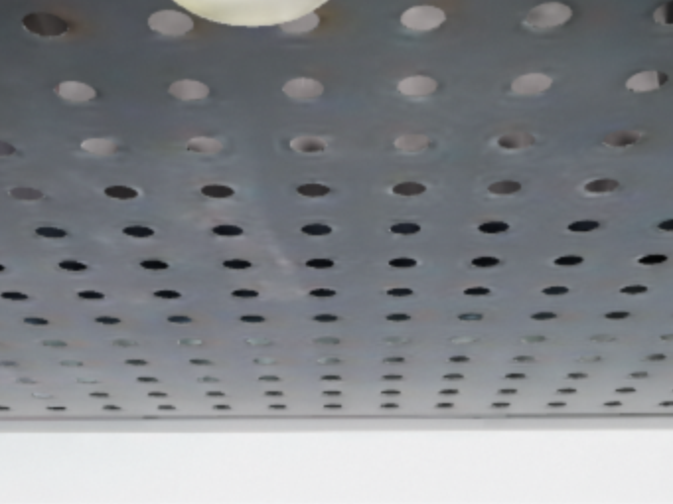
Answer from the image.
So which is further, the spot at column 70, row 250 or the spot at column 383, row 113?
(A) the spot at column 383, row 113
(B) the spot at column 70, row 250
B
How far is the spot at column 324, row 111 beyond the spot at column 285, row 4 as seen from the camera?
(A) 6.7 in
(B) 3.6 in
B
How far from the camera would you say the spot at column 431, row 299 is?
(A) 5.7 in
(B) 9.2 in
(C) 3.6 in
B
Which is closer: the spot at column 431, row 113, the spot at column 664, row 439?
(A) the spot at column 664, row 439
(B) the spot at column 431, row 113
B
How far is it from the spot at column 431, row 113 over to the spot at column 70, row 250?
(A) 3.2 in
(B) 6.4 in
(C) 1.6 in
A
